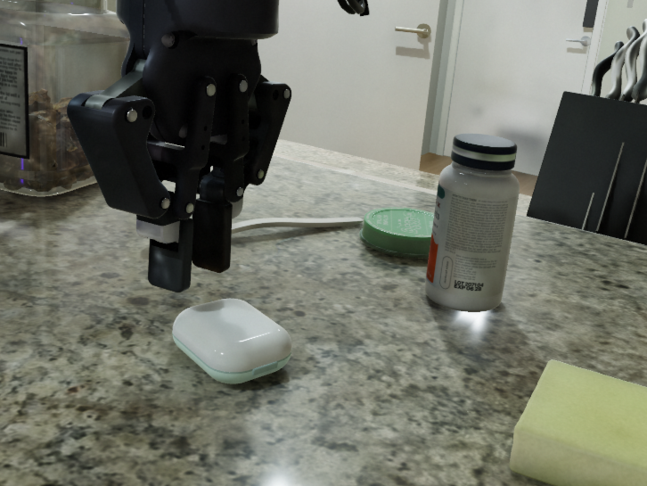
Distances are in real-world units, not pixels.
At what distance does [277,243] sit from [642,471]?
31.3 centimetres

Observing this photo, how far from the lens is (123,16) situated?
323mm

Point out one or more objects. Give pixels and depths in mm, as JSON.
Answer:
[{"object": "bottle", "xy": [465, 268], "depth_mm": 438}, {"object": "white case", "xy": [225, 333], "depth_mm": 359}]

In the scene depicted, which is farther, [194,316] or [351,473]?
[194,316]

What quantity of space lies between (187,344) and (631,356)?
0.25 meters

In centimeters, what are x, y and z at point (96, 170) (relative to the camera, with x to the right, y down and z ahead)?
(-9.8, -3.2, 32.7)

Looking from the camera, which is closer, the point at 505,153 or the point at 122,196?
the point at 122,196

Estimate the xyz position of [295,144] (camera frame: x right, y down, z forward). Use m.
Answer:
(-0.049, -0.177, 1.297)

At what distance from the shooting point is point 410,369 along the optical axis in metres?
0.38

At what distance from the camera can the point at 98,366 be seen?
368mm

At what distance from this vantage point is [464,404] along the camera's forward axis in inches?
13.97

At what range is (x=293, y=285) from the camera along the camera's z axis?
1.542 feet

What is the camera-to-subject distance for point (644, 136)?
2.212ft

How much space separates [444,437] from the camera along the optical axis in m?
0.33

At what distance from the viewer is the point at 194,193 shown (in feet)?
1.16

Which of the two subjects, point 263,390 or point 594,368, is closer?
point 263,390

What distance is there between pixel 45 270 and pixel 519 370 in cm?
28.9

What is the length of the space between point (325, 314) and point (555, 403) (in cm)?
15.6
